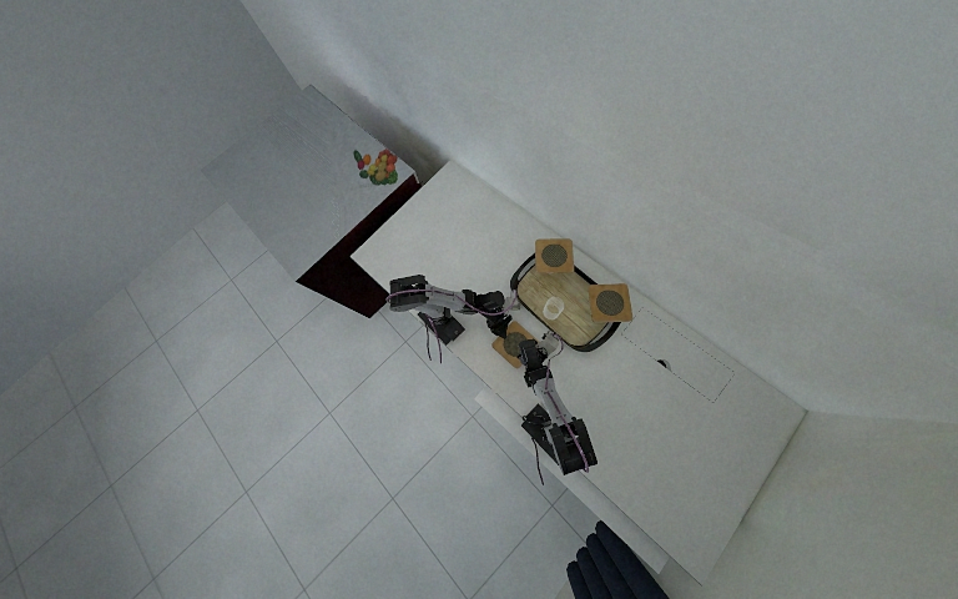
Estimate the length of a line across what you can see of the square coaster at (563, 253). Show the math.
Actual size ≈ 15.1 cm
Edge pixels: (535, 255), (573, 255)
Size in the image = 573 − 535 = 38 px
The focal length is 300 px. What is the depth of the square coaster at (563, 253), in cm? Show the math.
Distance from the camera = focal length × actual size / size in the image = 300 × 15.1 / 38 = 119.2 cm
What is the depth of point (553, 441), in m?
0.751
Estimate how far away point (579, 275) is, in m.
1.313
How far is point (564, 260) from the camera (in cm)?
120.9
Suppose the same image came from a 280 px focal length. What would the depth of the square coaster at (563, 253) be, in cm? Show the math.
Distance from the camera = focal length × actual size / size in the image = 280 × 15.1 / 38 = 111.3 cm
